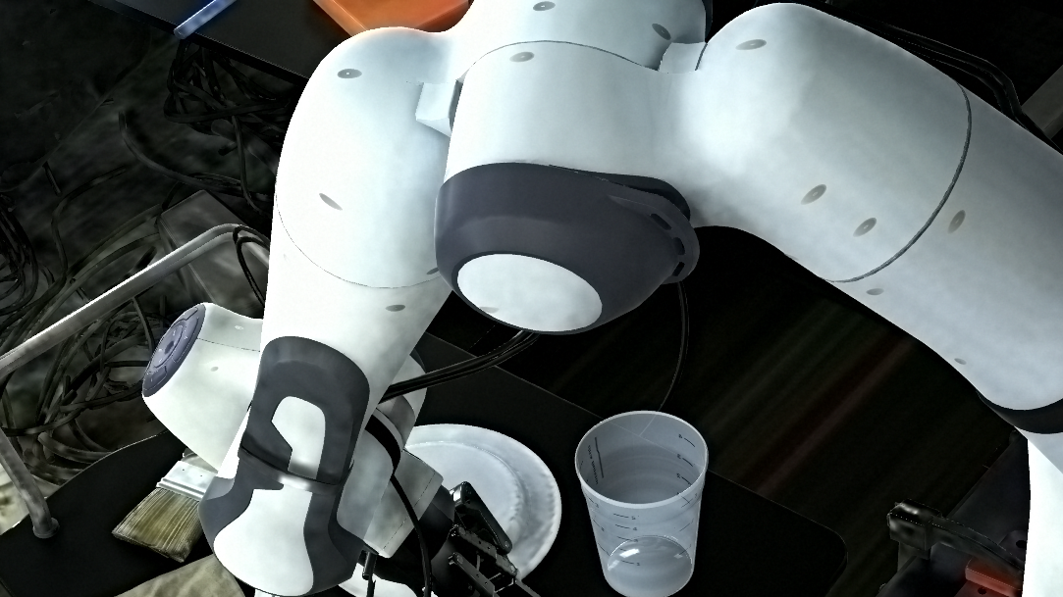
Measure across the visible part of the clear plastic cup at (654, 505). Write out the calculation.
Actual size ≈ 7.9 cm
Endpoints: (586, 505), (700, 505)
Apparent size = 700 − 586 = 114 px
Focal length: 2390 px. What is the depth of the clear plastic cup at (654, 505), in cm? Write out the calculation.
Distance from the camera = focal length × actual size / apparent size = 2390 × 7.9 / 114 = 165.6 cm
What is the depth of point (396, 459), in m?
1.446
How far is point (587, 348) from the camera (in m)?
2.934
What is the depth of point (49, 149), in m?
3.132
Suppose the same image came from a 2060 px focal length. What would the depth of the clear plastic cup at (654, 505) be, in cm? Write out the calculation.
Distance from the camera = focal length × actual size / apparent size = 2060 × 7.9 / 114 = 142.8 cm
